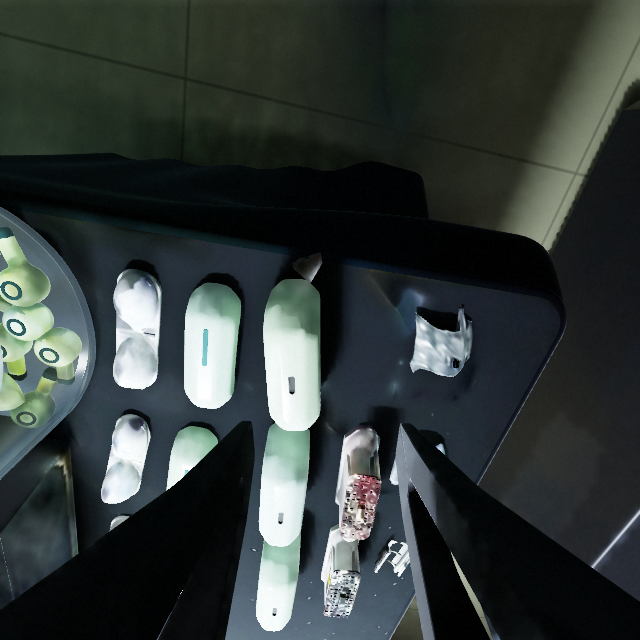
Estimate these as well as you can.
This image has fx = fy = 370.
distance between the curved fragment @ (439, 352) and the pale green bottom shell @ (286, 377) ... 0.065 meters
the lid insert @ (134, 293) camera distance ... 0.139 meters
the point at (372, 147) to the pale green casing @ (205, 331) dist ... 0.307 meters
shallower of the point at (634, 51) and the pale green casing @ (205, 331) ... The pale green casing @ (205, 331)
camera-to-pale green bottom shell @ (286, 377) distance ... 0.131 meters
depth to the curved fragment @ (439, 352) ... 0.152 meters
